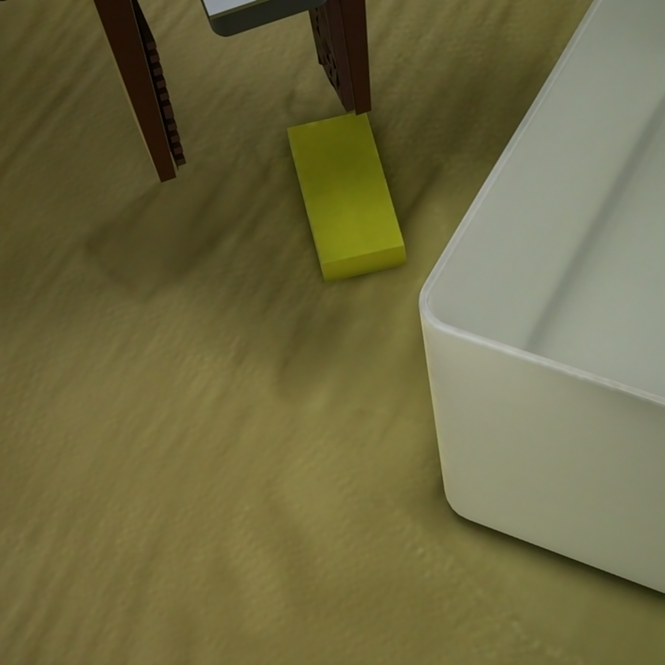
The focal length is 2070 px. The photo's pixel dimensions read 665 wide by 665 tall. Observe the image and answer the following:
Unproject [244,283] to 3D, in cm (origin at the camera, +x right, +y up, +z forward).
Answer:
(-2.1, 1.2, 49.5)

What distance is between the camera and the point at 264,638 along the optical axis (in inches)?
17.20

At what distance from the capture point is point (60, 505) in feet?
1.520

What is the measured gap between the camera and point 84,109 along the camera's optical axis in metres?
0.536

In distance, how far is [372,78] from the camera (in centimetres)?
53.1

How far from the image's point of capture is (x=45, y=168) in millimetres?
525

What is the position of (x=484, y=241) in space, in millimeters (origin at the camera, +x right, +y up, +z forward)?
(31, 18, 419)

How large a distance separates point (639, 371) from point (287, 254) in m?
0.091

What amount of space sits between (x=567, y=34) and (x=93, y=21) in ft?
0.417

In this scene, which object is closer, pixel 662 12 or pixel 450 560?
pixel 450 560

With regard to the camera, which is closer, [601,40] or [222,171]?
[601,40]

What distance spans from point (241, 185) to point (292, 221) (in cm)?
1.8

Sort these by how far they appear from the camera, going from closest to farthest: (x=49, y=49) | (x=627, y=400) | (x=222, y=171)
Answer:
1. (x=627, y=400)
2. (x=222, y=171)
3. (x=49, y=49)

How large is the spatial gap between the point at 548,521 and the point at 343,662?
5.2cm

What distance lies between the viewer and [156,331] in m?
0.490

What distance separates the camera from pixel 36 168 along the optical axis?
0.526 metres

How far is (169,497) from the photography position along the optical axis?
461 mm

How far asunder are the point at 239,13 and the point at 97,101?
15.6 centimetres

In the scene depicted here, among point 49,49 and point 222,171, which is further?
point 49,49

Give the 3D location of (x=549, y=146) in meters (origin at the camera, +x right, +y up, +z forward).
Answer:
(0.046, 0.039, 0.438)

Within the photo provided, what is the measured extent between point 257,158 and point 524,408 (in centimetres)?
14.4

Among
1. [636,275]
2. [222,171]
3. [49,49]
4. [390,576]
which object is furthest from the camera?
[49,49]

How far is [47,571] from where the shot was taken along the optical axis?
45.3 cm
